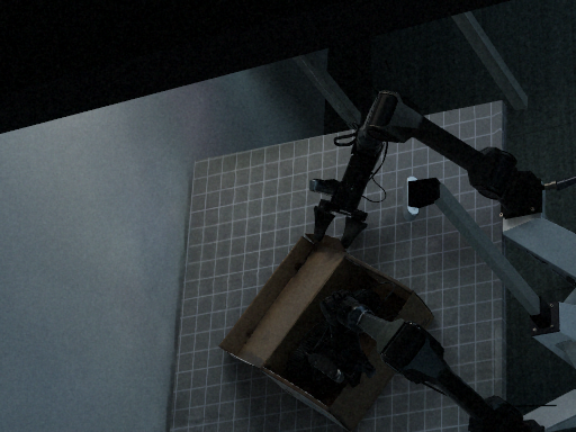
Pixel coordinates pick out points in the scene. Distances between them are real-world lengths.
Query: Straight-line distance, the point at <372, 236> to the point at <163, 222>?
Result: 0.53m
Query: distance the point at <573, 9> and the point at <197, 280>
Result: 1.51m
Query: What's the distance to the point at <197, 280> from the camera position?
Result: 4.71m
